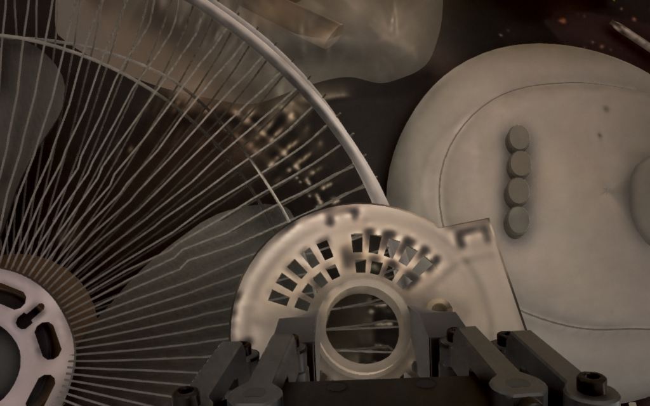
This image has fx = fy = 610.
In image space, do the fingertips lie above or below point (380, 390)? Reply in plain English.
In the picture, the fingertips are above point (380, 390).
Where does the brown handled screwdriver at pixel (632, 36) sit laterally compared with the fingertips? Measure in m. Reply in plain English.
Should be 0.197 metres right.
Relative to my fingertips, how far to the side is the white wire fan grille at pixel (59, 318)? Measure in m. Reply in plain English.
About 0.147 metres left.
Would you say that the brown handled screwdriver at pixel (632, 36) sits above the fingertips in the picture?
Yes.
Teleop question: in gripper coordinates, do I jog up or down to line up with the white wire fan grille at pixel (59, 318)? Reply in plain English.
The gripper should go down.
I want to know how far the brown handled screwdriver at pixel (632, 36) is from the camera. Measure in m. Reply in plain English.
I'd say 0.422 metres.
